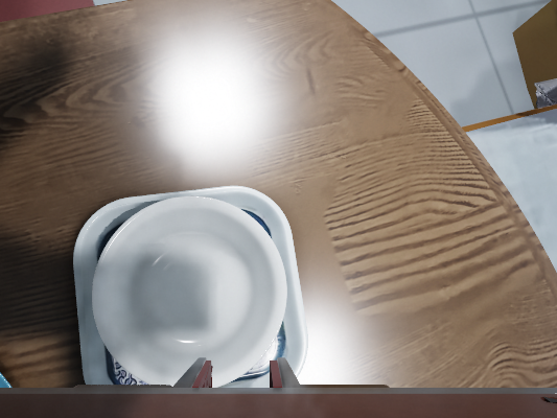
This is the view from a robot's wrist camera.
Operator: So how far is the surface at (x=537, y=45) from the small white bowl @ (x=227, y=287)?
Robot: 1.264 m
Operator: Give me the difference in range between the surface at (x=537, y=45) and the small white bowl @ (x=227, y=287), the first being farther.
Robot: 0.928 m
Operator: Does the surface at (x=373, y=327) sit beyond the 0.2 m mark from the camera? Write 1 for yes and 0 for no.
Robot: 1
Operator: Estimate the real-world distance between the surface at (x=100, y=38) and the surface at (x=274, y=91).
Robot: 0.142 m
Operator: Has the surface at (x=420, y=229) got more than 0.2 m of space between it and the camera? Write 1 for yes and 0 for no.
Robot: 1
